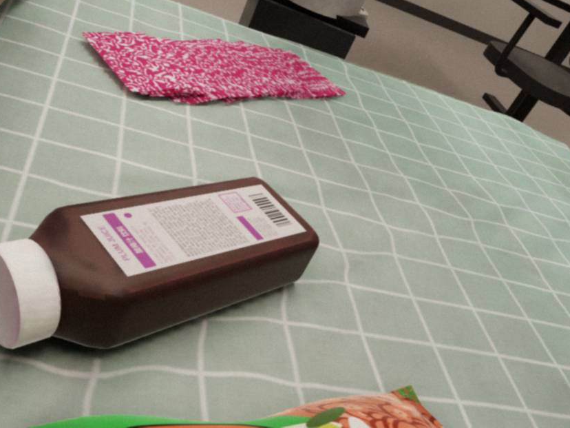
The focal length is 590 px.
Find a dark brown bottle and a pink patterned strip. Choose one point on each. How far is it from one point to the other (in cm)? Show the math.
Dark brown bottle: pixel (133, 248), depth ≈ 25.1 cm
Pink patterned strip: pixel (284, 72), depth ≈ 57.3 cm
Difference in the image plane ≈ 16.4 cm
Depth difference = 57.3 − 25.1 = 32.2 cm
Distance = √(difference in the image plane² + depth difference²) = √(16.4² + 32.2²) = 36.1 cm
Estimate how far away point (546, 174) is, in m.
0.661
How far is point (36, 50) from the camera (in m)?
0.429
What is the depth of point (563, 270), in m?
0.489
